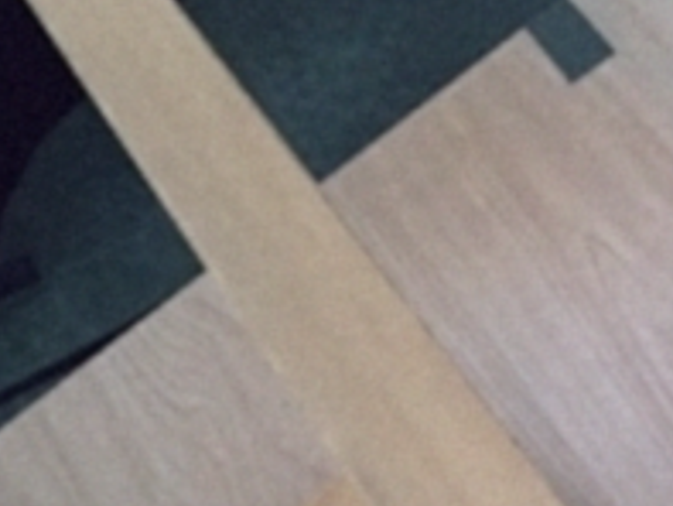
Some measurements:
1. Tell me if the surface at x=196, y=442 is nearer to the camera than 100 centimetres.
yes
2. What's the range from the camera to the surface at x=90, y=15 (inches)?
5.1 inches
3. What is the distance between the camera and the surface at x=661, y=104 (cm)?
47.6 centimetres
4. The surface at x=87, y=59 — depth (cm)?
12.6 centimetres
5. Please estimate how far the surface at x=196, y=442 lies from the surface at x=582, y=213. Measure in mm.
166 millimetres
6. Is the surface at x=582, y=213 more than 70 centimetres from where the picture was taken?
no
